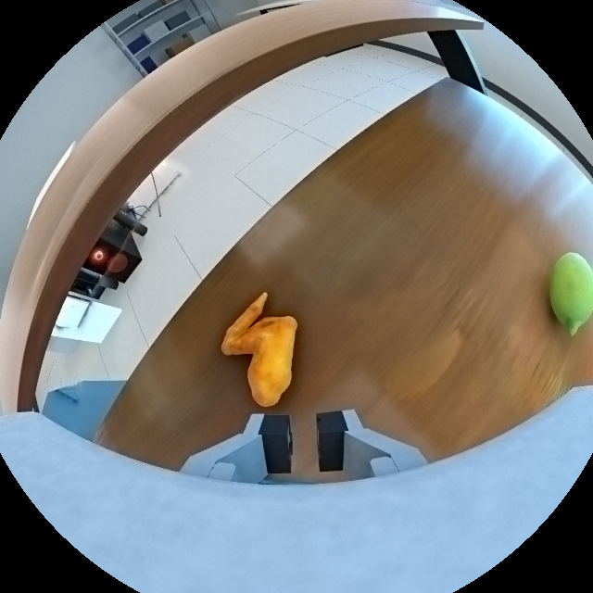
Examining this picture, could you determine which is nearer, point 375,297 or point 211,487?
point 211,487

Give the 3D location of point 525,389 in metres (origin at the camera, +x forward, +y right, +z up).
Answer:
(0.101, 0.172, -0.070)

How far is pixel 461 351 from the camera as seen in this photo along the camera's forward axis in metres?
0.12

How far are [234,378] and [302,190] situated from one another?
159mm

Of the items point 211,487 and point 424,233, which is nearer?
point 211,487

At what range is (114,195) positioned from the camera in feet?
0.21

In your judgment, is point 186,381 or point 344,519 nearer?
point 344,519

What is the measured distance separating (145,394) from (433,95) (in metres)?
0.48

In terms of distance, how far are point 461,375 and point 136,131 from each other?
0.22m

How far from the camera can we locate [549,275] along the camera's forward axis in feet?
0.37

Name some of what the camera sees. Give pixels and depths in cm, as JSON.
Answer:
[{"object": "orange chicken wing", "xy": [271, 376], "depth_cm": 12.6}, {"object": "green lime", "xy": [558, 285], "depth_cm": 9.0}]

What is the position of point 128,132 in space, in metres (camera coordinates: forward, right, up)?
(0.065, -0.076, 0.074)

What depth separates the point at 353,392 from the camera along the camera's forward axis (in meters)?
0.14

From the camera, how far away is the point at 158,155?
6.7 centimetres

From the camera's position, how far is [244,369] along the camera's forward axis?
6.17 inches

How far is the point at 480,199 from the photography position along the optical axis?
0.14 m

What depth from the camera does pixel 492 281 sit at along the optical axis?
12.8 centimetres

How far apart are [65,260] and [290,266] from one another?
0.461 feet
